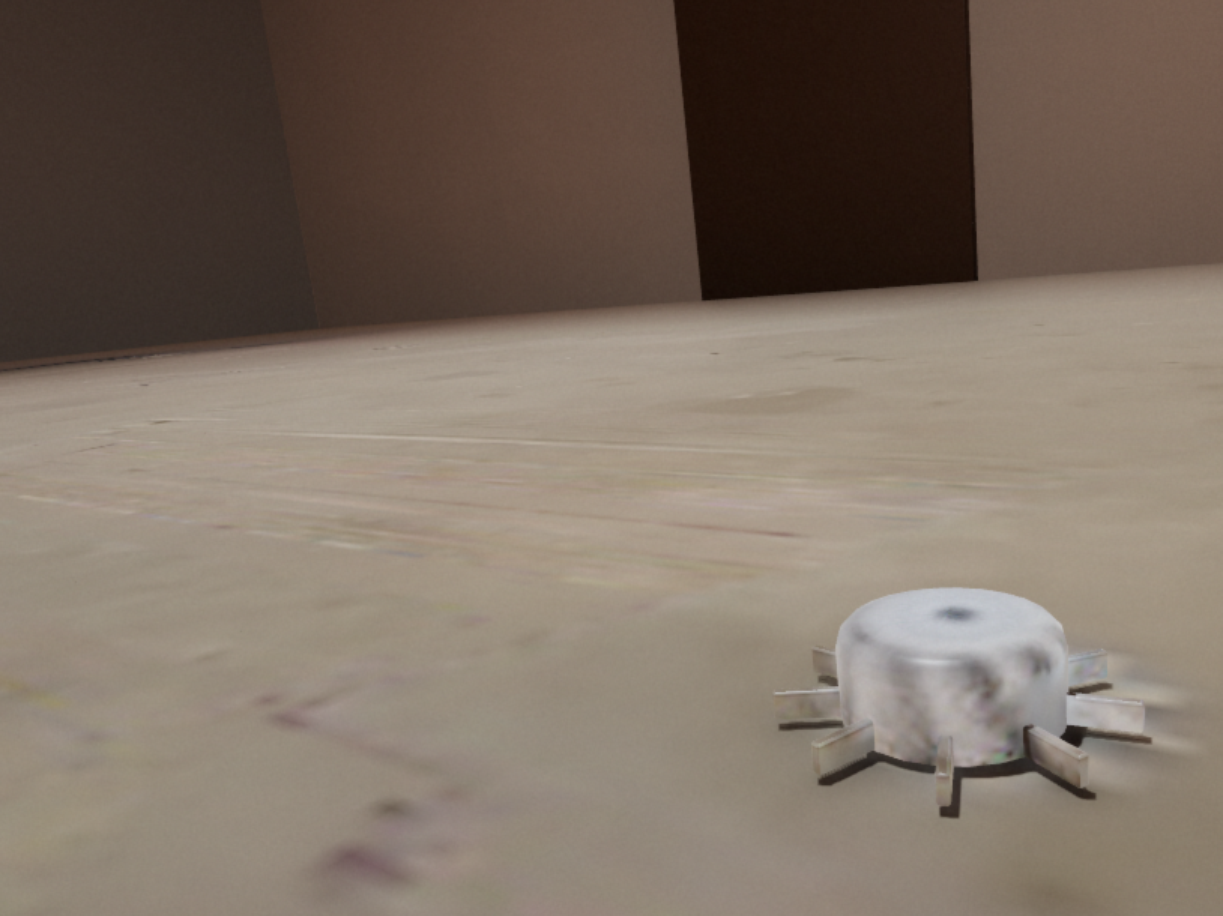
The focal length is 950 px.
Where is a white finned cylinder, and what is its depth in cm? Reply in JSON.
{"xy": [914, 683], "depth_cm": 14.0}
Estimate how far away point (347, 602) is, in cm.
25.1
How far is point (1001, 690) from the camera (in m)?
0.138
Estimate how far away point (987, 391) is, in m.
0.523
